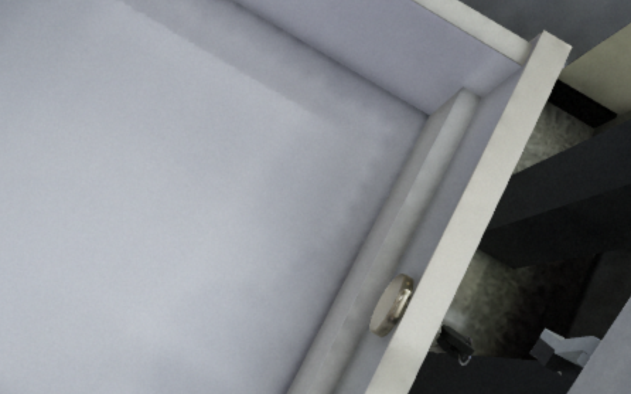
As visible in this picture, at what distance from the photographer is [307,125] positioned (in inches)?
22.00

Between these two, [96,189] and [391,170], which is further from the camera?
[391,170]

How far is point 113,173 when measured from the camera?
52.0 cm

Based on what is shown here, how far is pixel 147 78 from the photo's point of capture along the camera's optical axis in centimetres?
54.0

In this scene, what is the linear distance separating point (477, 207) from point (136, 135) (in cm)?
26.9

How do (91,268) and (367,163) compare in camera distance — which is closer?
(91,268)

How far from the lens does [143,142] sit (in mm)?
530

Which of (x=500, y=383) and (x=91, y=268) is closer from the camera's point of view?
(x=91, y=268)

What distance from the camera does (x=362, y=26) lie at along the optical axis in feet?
1.66

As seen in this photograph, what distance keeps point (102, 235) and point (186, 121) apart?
112mm

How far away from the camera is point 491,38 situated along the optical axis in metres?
0.45

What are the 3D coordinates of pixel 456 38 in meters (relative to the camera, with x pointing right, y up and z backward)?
(0.095, 0.106, -0.465)

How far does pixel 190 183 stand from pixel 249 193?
0.05 m

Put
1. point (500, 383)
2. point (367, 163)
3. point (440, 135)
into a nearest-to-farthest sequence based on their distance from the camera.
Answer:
point (440, 135), point (367, 163), point (500, 383)

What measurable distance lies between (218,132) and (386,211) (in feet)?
0.49

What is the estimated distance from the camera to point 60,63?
1.736ft

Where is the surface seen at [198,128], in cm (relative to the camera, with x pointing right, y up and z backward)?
(-9.4, 5.5, -54.0)

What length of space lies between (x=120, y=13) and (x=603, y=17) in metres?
0.97

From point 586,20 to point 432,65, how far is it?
88.0 cm

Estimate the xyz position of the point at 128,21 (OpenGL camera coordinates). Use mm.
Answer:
(-152, 141, -546)

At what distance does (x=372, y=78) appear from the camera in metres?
0.57

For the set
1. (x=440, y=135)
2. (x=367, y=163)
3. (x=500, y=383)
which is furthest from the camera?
(x=500, y=383)

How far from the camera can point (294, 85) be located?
56.3cm
